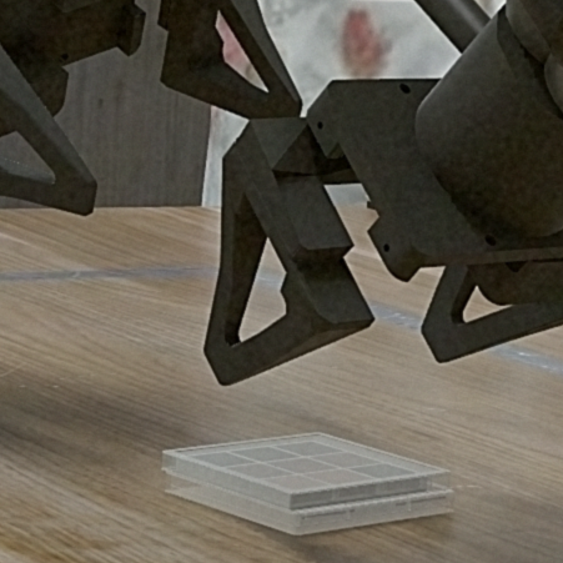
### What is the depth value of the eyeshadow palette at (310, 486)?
Approximately 891 mm.

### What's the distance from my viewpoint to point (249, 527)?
Approximately 886 mm.

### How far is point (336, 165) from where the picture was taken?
Approximately 846 mm.

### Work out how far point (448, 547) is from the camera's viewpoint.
Approximately 875 mm.

